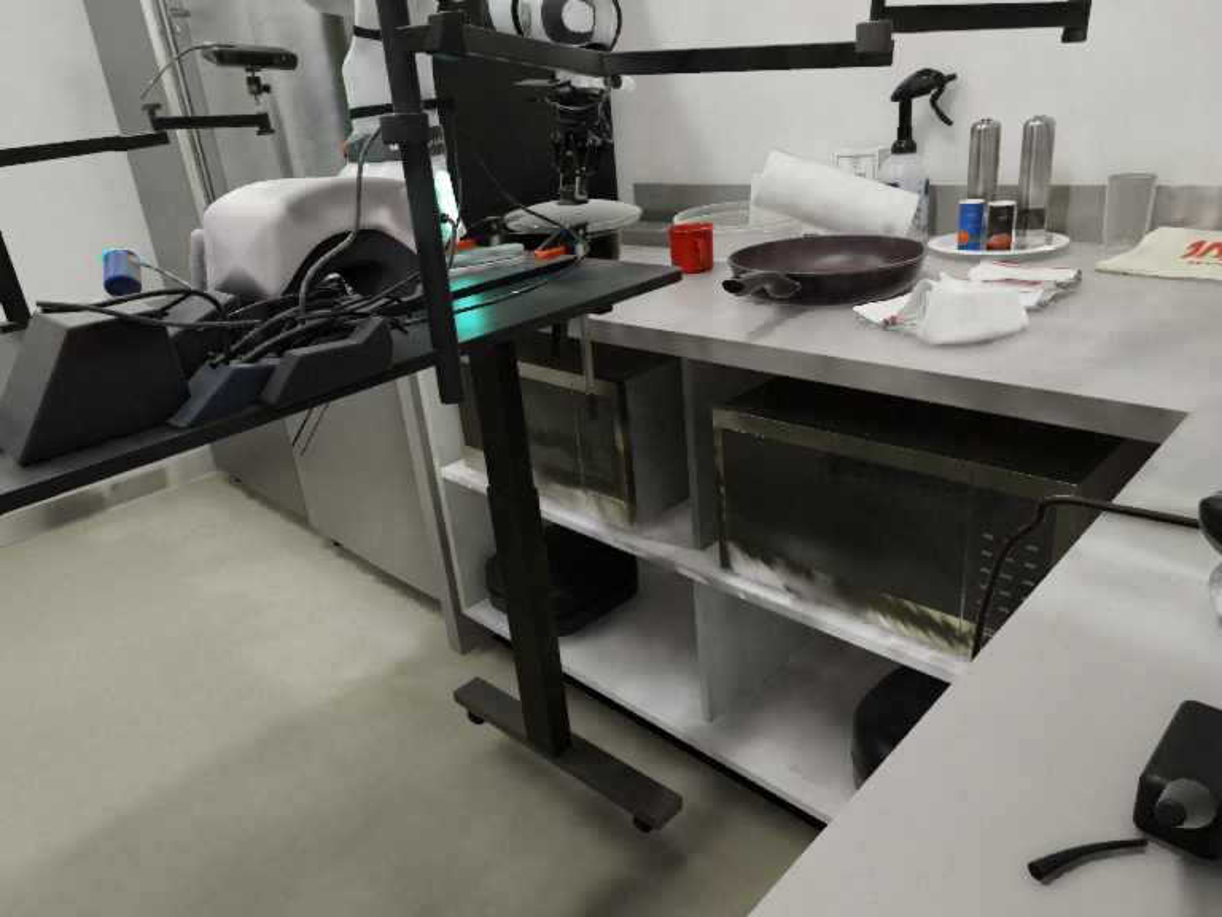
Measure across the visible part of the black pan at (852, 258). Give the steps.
Actual span ≈ 28.3 cm
Edges: (730, 269), (921, 269)
Apparent span = 921 − 730 = 191 px
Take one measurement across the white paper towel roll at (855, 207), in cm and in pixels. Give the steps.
Actual span ≈ 28.1 cm
Edges: (760, 176), (910, 225)
Apparent span = √((910 − 760)² + (225 − 176)²) = 158 px
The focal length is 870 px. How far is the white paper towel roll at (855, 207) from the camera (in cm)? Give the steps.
Depth = focal length × actual span ÷ apparent span = 870 × 28.1 ÷ 158 = 154.7 cm
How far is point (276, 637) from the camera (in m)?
2.29
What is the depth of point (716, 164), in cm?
207.5
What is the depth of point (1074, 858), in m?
0.37
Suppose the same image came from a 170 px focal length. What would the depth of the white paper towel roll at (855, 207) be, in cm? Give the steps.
Depth = focal length × actual span ÷ apparent span = 170 × 28.1 ÷ 158 = 30.2 cm
